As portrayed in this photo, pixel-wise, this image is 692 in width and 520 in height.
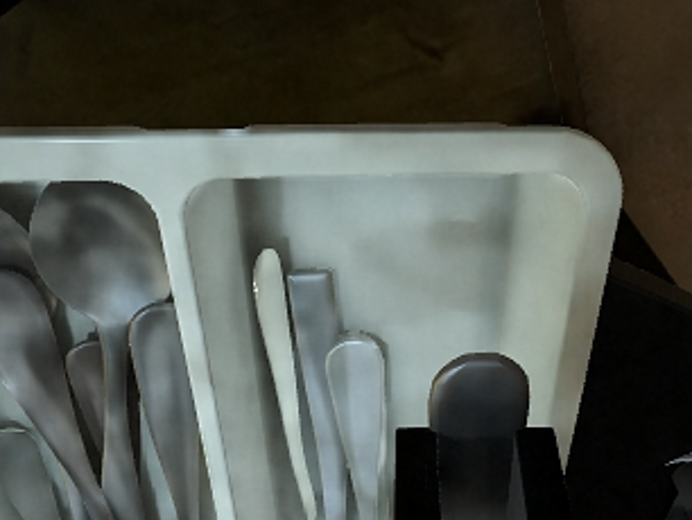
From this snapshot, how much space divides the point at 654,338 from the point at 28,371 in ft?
0.653

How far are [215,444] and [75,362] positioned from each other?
0.192 feet

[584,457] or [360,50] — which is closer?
[584,457]

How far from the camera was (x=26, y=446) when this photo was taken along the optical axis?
0.245 metres

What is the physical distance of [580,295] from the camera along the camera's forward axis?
0.167 metres

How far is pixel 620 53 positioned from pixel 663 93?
0.292 feet

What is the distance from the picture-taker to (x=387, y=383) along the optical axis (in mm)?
237

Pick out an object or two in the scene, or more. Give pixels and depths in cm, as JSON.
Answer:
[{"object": "spoon", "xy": [1, 328], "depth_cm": 20.8}, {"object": "fork", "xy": [279, 344], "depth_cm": 20.8}, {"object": "forks", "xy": [480, 453], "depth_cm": 12.1}]

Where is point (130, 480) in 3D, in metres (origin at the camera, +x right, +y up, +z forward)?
(-0.074, -0.076, 0.248)

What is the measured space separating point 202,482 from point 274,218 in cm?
11.4

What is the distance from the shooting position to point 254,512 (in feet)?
0.762

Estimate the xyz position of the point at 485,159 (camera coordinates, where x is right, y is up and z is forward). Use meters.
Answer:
(0.029, 0.021, 0.148)

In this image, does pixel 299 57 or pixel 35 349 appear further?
pixel 299 57

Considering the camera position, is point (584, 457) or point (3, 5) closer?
point (584, 457)

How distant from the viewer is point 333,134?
14.5 cm

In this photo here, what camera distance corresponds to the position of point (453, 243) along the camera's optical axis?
0.208 m

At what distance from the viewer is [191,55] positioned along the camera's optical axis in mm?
914

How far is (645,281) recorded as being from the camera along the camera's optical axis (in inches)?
9.03
